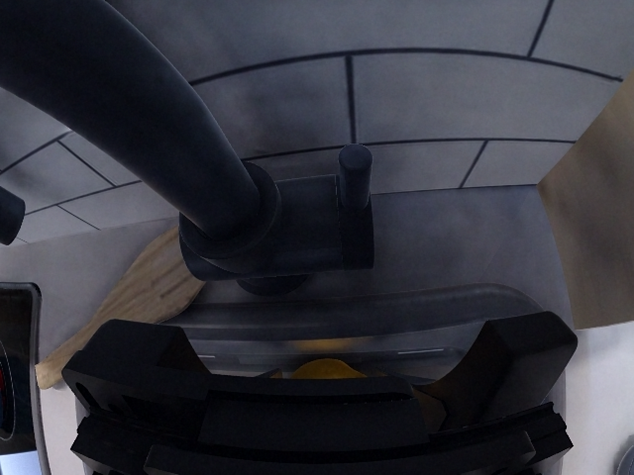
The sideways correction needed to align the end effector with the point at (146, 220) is 9.4 centimeters to the left.
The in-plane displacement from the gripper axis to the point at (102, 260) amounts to 12.6 centimeters to the left and 6.1 centimeters up.
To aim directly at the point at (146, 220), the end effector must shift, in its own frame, up.
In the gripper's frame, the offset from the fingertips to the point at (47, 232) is 18.4 centimeters to the left, 7.6 centimeters up and 2.0 centimeters forward.
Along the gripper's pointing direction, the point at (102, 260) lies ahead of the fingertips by 1.2 centimeters.
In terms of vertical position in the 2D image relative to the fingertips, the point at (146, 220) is further up.
